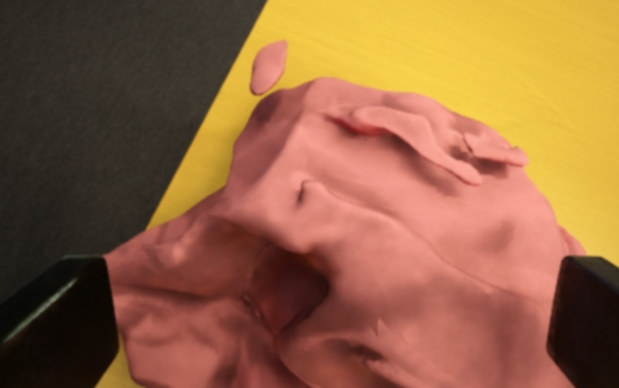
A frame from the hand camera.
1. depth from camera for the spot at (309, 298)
11.5 centimeters.
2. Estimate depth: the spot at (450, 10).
It's roughly 30.8 centimeters from the lens.
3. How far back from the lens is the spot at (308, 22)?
I'd estimate 27.9 centimeters.
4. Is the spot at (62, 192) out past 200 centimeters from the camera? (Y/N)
N.
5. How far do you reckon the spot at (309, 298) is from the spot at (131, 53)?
About 116.5 centimeters.
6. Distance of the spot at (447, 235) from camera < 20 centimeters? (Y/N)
Y.
